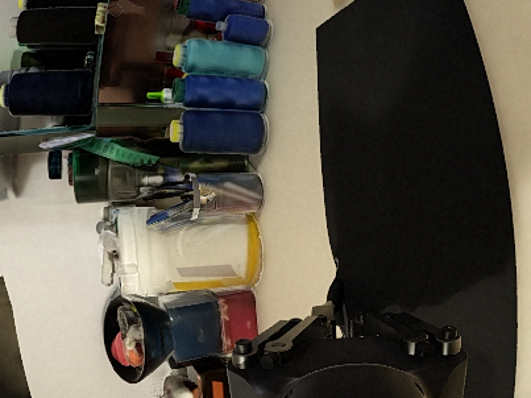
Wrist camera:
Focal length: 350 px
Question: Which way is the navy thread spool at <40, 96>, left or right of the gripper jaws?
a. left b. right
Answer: a. left

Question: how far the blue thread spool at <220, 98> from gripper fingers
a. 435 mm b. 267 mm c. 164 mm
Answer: b. 267 mm

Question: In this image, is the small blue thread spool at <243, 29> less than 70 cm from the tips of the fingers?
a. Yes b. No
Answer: a. Yes

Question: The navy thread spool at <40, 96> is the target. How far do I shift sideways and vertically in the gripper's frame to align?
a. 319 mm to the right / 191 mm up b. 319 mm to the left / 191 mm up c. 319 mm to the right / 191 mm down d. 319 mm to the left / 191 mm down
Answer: b. 319 mm to the left / 191 mm up

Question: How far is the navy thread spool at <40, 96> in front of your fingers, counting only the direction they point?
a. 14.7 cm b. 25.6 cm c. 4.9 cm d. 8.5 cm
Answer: c. 4.9 cm

